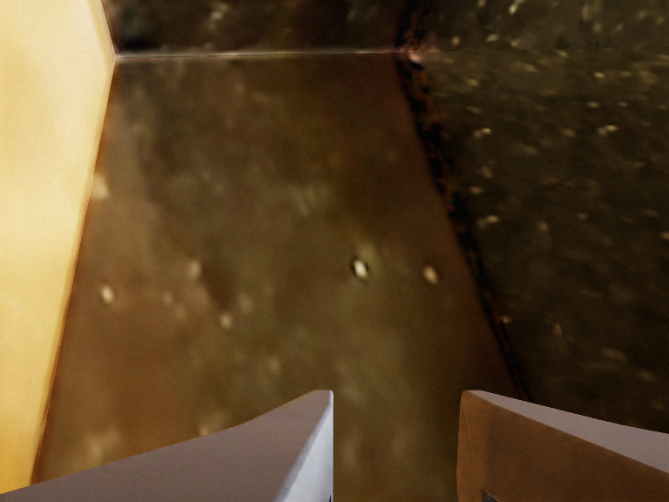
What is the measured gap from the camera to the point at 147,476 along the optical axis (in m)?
0.04

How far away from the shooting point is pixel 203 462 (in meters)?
0.04

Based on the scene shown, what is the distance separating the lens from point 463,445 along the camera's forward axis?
8.9 centimetres

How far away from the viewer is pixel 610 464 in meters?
0.05

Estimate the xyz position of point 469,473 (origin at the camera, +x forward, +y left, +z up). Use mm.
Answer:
(85, -16, -27)

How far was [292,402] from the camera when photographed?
7.5 cm

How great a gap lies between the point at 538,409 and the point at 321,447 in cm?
2.3

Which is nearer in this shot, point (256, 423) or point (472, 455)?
point (256, 423)

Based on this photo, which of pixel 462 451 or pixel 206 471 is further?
pixel 462 451

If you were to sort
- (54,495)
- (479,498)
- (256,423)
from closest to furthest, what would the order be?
1. (54,495)
2. (256,423)
3. (479,498)

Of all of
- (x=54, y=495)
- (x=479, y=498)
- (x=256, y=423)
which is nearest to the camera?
(x=54, y=495)

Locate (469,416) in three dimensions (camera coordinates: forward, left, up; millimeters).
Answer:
(85, -16, -20)

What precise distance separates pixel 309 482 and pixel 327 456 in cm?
2.0

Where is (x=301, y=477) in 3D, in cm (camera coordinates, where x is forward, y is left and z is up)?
(4.3, 0.2, -1.4)

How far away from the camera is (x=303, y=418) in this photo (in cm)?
6.2

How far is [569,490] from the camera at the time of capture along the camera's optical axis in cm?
5.3

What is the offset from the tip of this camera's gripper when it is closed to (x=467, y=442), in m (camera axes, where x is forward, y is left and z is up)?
(-0.007, -0.008, 0.001)

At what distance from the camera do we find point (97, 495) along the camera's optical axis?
0.112 ft

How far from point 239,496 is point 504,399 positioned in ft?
0.17

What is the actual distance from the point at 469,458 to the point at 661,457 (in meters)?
0.04

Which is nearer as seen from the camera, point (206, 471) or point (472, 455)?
point (206, 471)

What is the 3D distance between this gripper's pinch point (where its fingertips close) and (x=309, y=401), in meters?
0.02

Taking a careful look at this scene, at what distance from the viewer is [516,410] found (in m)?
0.07
